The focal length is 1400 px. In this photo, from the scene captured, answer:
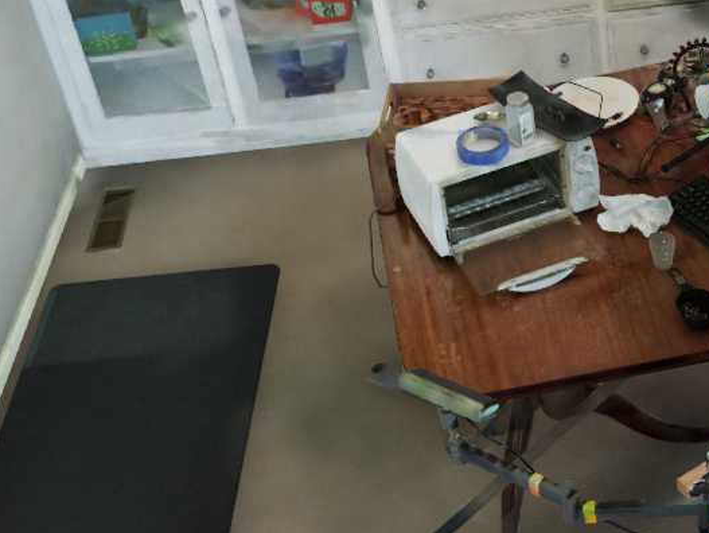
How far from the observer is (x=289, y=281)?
13.862ft

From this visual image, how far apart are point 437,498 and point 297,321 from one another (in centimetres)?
83.3

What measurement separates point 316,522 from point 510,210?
3.224ft

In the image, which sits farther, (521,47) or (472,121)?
(521,47)

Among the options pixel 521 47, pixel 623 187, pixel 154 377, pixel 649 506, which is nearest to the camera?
pixel 649 506

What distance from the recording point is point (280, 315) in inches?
161.80

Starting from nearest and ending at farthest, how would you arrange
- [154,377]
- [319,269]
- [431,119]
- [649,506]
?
[649,506], [431,119], [154,377], [319,269]

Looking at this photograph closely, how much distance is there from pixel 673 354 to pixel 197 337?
71.44 inches

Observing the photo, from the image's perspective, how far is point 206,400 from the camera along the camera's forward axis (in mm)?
3863

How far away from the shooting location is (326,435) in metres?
3.69

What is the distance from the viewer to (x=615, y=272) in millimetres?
2814

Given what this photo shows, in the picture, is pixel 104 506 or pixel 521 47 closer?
pixel 104 506

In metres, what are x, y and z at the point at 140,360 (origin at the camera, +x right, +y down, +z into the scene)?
(-0.612, 0.268, 4.047)

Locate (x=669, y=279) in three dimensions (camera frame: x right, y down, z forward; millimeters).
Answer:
(625, 25, 2769)

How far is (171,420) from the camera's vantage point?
150.57 inches

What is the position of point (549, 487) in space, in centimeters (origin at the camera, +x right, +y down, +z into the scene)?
(29.2, 33.2, 210.0)

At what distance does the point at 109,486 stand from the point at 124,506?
9.2cm

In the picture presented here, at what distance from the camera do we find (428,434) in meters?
3.63

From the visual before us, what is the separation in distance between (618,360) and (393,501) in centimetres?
102.6

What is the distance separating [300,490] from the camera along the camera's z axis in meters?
3.56

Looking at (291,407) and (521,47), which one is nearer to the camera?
(291,407)

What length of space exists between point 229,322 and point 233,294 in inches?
5.08

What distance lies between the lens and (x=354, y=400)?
12.393 ft
